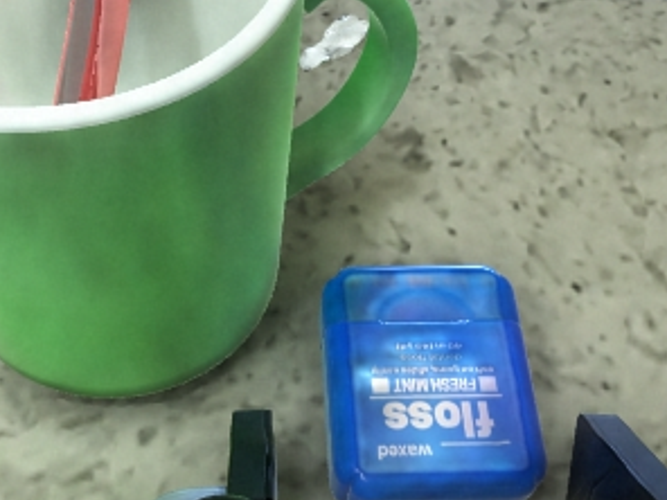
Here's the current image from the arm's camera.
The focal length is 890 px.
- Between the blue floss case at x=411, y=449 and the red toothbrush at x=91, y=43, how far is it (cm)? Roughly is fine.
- around 9 cm
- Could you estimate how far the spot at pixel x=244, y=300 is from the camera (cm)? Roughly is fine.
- around 17 cm
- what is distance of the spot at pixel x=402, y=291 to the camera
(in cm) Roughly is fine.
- around 19 cm
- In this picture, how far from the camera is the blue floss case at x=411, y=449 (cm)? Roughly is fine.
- around 16 cm
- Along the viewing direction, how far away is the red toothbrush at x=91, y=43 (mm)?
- around 158 mm
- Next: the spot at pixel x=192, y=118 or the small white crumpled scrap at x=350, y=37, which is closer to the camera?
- the spot at pixel x=192, y=118
